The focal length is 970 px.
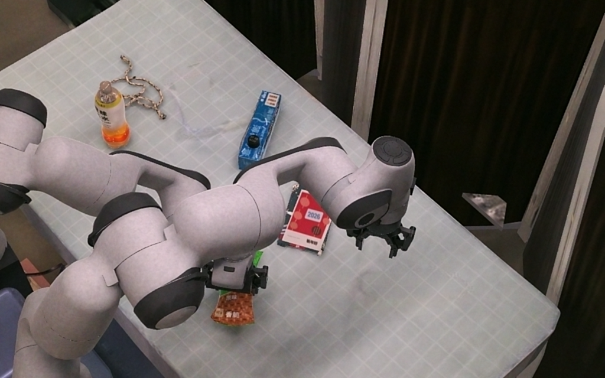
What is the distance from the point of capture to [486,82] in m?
2.445

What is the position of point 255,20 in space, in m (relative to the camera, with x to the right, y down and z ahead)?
(-0.148, -0.533, 3.056)

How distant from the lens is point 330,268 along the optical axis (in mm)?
2162

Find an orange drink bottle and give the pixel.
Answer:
[110,109]

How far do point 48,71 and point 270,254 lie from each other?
783 mm

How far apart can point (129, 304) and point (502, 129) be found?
3.685 ft

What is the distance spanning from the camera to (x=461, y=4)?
2.217 meters

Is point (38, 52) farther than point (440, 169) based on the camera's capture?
No

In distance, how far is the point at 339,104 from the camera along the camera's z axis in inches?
107.88

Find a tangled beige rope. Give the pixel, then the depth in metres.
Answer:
[134,99], 2.378 metres

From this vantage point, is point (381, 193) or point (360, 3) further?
point (360, 3)

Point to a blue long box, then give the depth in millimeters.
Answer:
[265,112], 2337 millimeters

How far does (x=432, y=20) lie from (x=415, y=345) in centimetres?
75.8

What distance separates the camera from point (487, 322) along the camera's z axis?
2.092 metres

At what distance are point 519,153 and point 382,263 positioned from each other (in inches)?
28.76

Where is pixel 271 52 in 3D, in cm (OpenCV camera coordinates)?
(-10.2, -44.6, 317.1)

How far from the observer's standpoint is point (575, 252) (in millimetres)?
2070

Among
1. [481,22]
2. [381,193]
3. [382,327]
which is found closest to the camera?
[381,193]

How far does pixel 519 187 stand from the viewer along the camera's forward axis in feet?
9.379

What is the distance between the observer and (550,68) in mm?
2400
